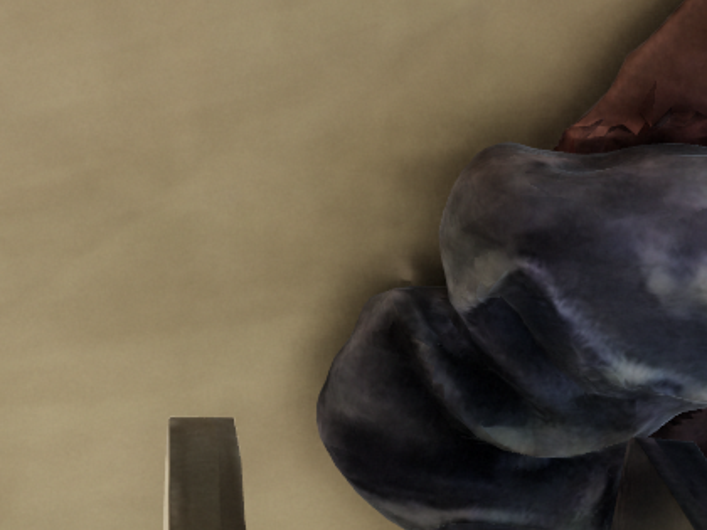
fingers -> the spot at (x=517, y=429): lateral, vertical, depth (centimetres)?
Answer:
Right by 1.4 cm, up by 0.3 cm, forward by 1.4 cm.
